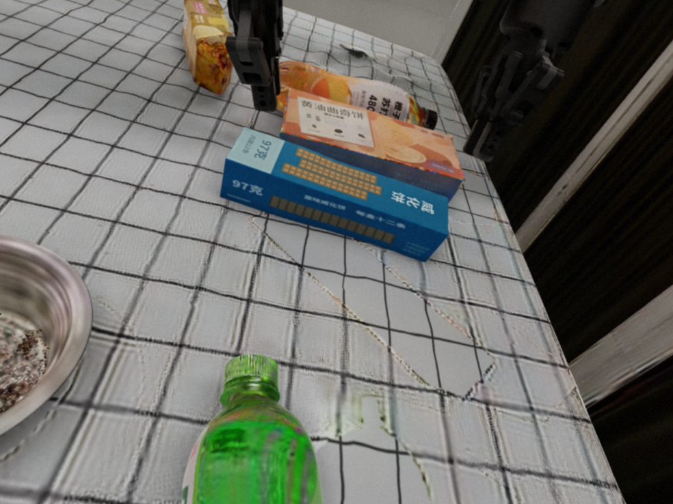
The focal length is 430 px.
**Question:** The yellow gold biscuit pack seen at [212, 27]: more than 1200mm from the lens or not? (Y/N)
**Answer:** N

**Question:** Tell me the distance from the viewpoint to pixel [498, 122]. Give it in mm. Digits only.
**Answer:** 439

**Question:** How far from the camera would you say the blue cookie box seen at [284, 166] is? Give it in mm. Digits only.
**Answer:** 373

